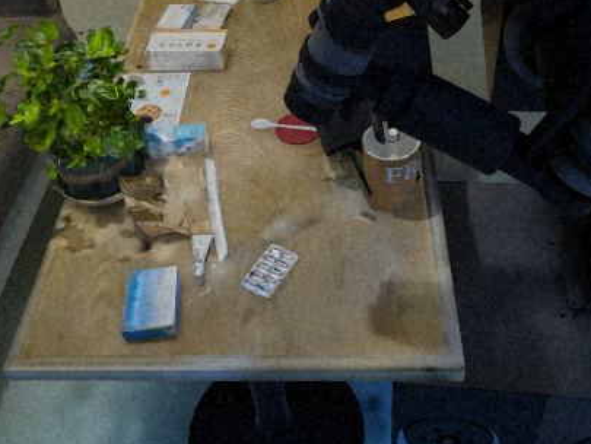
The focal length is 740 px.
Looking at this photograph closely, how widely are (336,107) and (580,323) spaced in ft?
2.946

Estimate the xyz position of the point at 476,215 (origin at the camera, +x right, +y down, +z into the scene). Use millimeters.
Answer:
(411, -15, 1676)

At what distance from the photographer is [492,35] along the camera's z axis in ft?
3.448

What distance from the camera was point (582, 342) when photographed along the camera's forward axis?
144.1cm

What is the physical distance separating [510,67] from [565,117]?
277 mm

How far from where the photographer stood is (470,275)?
156.7cm

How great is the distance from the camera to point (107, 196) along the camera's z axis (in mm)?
1257

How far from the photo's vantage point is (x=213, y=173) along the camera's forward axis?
1.277 meters

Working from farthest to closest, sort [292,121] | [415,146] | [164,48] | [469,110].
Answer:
[164,48] > [292,121] > [415,146] > [469,110]

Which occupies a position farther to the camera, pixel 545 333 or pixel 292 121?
pixel 545 333

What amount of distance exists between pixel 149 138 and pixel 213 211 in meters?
0.195

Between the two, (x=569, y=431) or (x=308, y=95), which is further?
(x=569, y=431)

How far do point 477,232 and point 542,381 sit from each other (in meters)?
0.371

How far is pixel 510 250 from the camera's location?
1602mm

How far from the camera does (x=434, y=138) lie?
78.8cm

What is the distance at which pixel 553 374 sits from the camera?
1.402 meters

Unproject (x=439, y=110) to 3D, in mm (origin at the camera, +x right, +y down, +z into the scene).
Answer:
(153, -118, 771)
